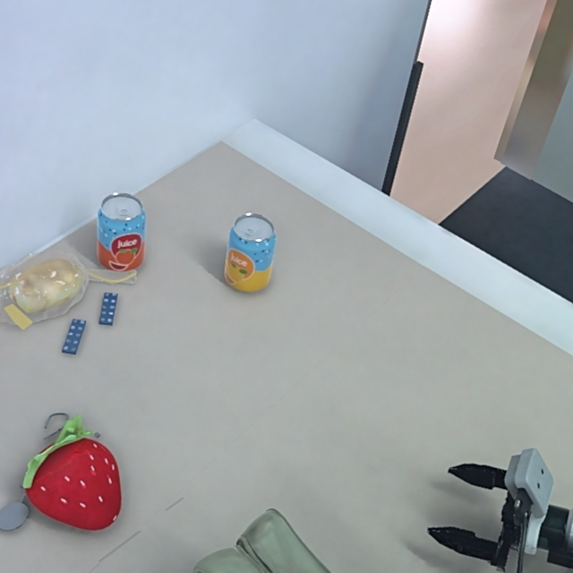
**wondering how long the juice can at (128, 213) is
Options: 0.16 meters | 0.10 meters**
0.10 meters

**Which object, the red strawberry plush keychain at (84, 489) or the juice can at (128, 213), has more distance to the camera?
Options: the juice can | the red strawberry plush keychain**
the juice can

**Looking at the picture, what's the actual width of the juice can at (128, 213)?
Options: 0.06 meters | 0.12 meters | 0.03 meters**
0.06 meters

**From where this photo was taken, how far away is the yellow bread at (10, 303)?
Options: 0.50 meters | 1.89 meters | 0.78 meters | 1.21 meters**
1.21 meters

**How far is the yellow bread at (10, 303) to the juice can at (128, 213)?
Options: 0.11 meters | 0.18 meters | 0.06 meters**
0.18 meters

